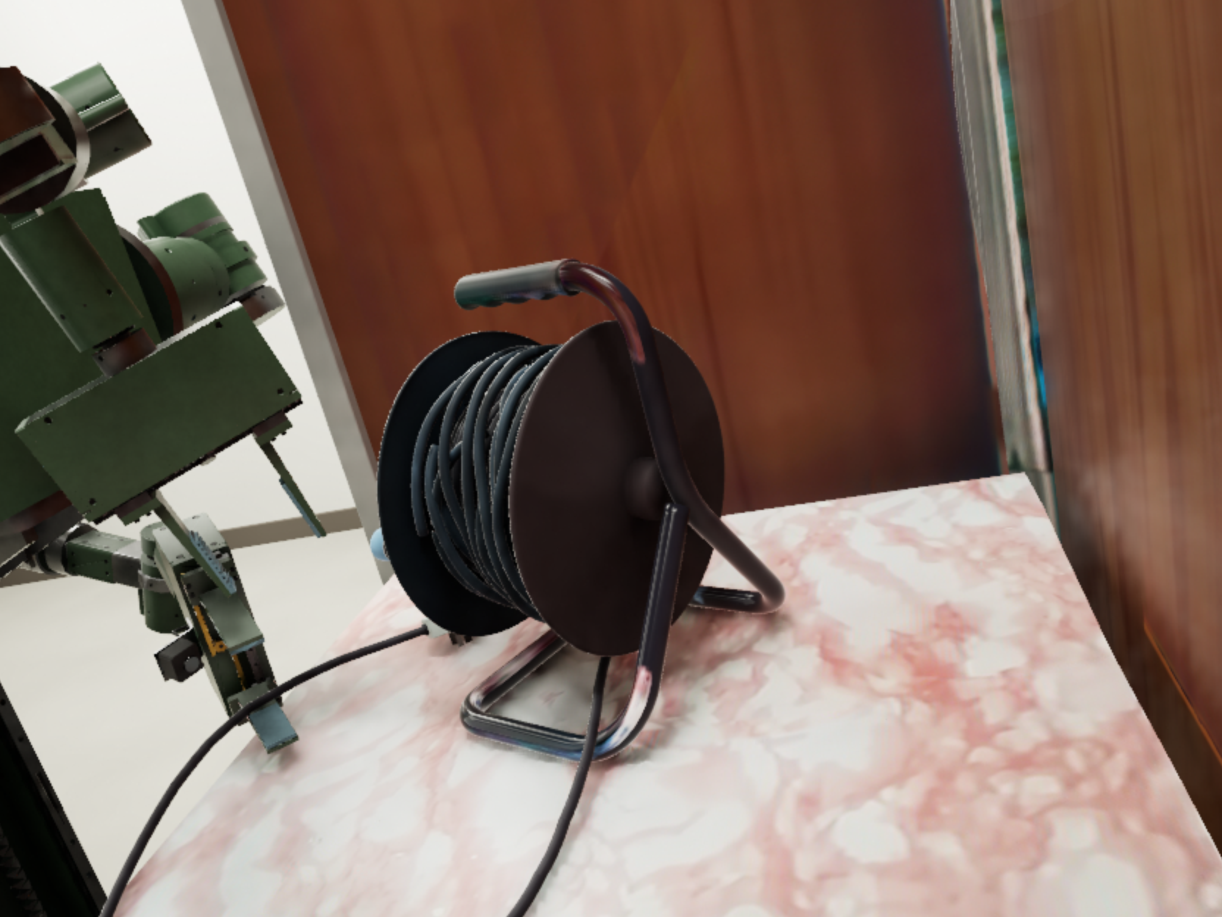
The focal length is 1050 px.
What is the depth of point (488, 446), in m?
0.71
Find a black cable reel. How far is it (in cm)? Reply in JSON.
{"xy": [610, 569], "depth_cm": 70.2}
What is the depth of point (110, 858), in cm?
212.4
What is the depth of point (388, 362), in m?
1.14
